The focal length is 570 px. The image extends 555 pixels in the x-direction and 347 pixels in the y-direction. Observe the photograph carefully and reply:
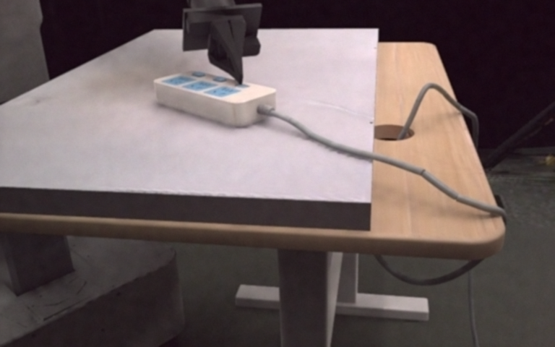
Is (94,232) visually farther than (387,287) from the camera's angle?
No

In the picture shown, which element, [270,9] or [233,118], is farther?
[270,9]

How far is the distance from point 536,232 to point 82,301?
4.295 feet

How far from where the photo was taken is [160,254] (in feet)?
4.043

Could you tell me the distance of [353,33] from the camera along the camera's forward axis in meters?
1.154

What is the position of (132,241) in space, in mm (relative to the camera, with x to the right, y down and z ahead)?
(-326, 152, 1289)

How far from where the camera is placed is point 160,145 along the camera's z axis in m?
0.613

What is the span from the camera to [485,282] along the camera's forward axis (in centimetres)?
149.5

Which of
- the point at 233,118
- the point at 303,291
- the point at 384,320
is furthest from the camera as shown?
the point at 384,320

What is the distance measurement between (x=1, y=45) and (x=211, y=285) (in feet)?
2.688

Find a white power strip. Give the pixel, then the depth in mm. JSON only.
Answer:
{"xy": [180, 90], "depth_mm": 704}

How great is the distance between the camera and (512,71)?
209.1cm

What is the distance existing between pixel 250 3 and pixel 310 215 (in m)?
1.803

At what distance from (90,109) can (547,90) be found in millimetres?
1854

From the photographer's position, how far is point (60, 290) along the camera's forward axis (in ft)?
3.685

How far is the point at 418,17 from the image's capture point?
2063 millimetres

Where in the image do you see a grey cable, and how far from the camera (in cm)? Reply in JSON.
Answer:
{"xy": [450, 101], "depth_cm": 74.3}

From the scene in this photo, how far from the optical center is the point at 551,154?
217.8 cm

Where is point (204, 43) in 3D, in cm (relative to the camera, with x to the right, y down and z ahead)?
(-9.7, -17.4, 76.4)
